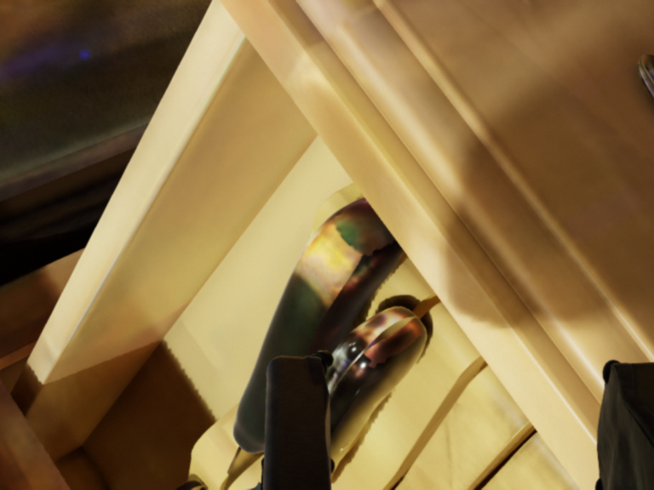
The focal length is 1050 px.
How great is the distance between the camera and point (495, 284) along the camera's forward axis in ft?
0.618

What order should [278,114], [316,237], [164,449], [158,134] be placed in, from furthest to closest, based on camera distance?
[164,449], [278,114], [158,134], [316,237]

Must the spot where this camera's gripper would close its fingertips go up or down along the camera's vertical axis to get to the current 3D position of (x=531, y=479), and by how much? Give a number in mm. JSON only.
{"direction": "down", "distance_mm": 41}

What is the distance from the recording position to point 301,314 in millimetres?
303

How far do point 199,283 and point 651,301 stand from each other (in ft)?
1.024

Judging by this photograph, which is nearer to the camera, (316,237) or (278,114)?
(316,237)

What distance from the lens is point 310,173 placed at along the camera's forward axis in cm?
39.8

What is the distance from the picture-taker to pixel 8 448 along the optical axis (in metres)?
0.459

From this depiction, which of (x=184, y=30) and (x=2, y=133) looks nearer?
(x=2, y=133)

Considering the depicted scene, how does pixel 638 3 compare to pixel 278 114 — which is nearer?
pixel 638 3

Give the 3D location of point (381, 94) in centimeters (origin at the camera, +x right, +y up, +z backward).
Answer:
(1.0, 2.8, -19.6)

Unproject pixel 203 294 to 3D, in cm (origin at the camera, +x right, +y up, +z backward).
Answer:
(-5.8, -2.3, -49.3)

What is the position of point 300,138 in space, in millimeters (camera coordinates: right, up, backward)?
(-10, 38, -375)

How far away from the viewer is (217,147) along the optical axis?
32.6cm

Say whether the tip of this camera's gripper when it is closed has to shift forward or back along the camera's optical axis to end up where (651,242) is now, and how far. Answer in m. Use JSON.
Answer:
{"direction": "forward", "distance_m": 0.060}

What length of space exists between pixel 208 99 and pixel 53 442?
38.2 cm

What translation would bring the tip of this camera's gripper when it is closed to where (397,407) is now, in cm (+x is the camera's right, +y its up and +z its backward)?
(0.6, -2.9, -21.0)

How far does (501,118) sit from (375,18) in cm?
3.1

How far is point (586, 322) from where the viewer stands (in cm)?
18.6

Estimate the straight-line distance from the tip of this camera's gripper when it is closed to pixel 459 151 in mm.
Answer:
68

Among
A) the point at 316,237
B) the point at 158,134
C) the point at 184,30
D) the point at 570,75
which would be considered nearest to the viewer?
the point at 570,75

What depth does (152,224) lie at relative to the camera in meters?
0.353

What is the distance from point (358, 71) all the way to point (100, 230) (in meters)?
0.185

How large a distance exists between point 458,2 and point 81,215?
0.354m

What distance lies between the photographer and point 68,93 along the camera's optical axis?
0.449m

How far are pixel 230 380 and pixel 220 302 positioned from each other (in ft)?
0.148

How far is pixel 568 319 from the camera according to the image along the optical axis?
0.612 ft
